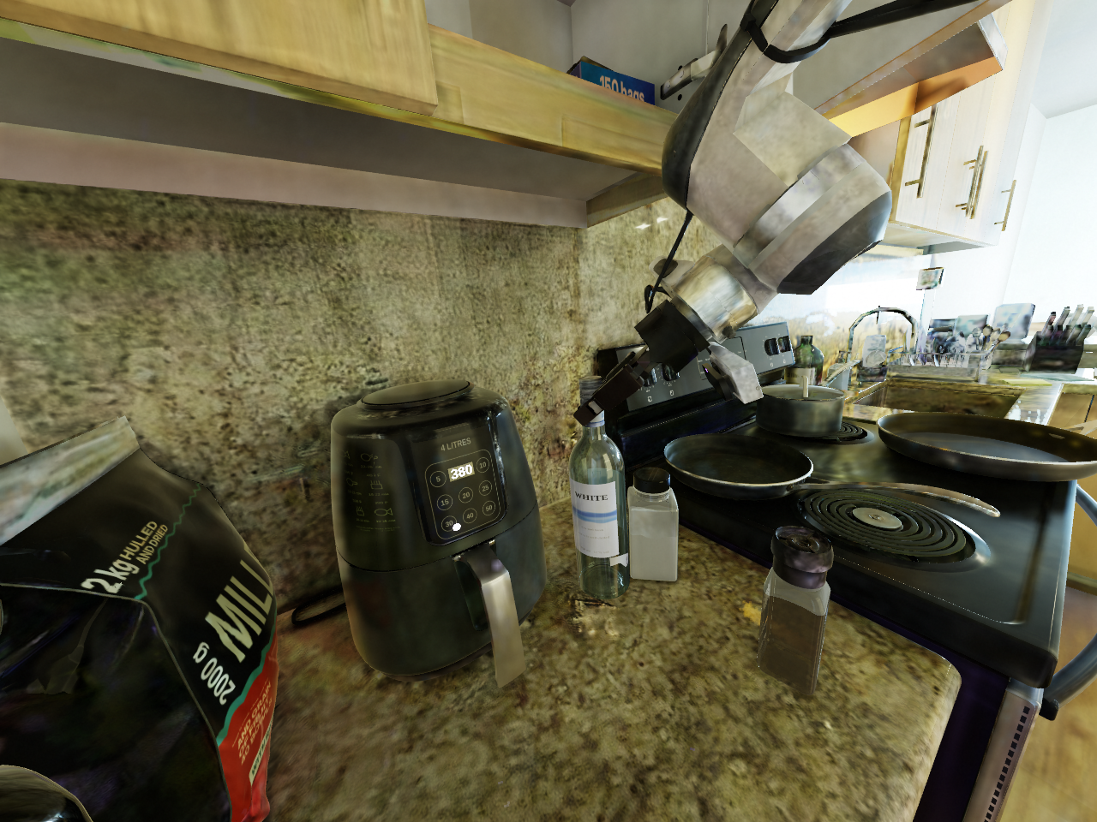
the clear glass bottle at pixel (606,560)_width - 7.3cm
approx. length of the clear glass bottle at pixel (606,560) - 25.4cm
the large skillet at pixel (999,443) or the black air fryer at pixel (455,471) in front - the black air fryer
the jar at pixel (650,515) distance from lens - 52.6cm
